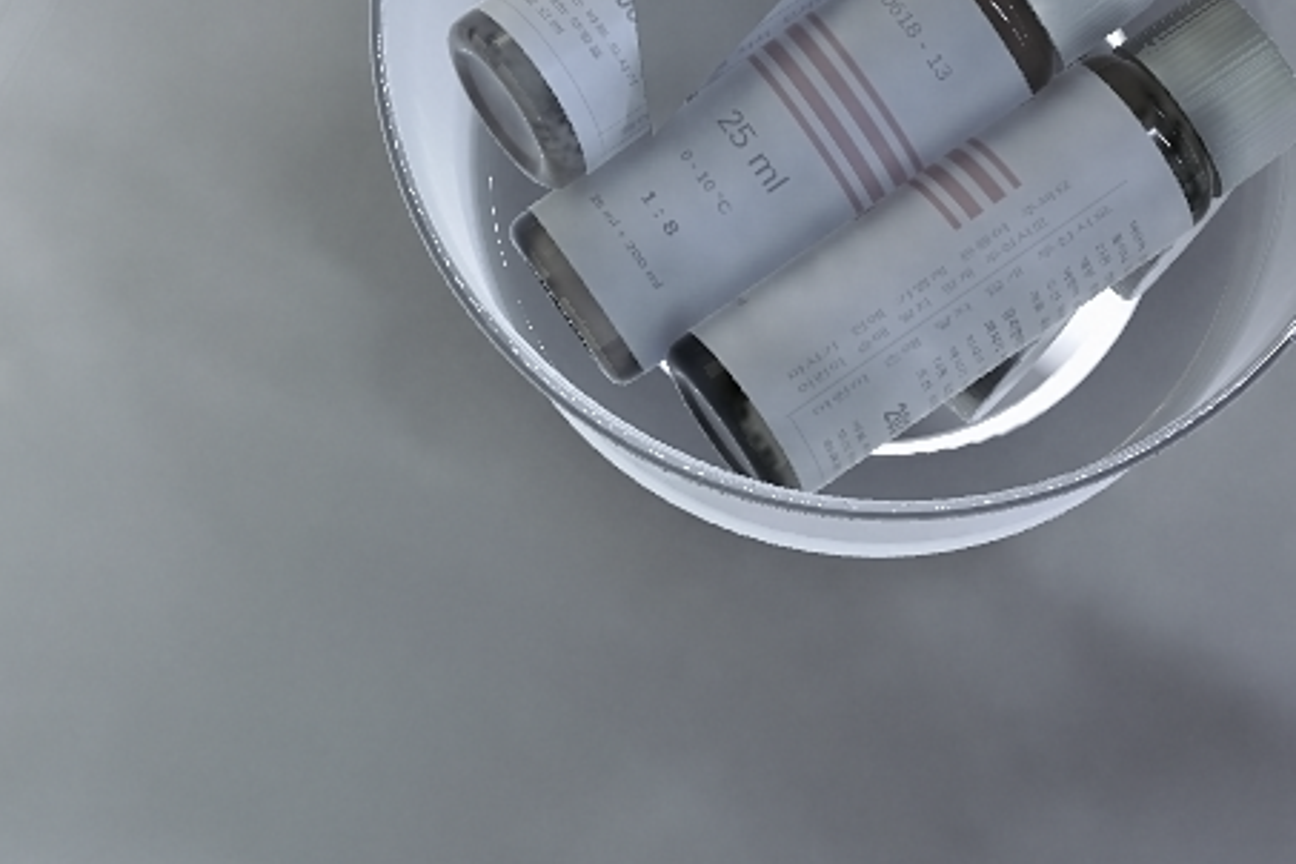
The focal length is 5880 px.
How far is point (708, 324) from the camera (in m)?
0.68
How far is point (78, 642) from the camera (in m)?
0.72
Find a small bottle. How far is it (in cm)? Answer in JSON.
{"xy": [968, 58], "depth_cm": 67.7}
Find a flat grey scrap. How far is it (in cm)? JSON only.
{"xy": [679, 35], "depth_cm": 67.8}
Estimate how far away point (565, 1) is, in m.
0.68
